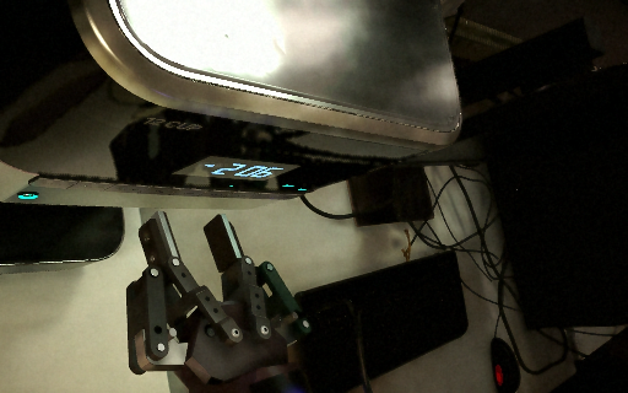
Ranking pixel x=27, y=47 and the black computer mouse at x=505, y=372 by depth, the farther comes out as the black computer mouse at x=505, y=372.
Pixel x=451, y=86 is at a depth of 11.8 inches.
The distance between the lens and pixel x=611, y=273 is 50.5 inches.
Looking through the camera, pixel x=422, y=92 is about 10.9 inches away.
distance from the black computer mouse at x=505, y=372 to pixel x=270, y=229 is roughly 25.0 inches
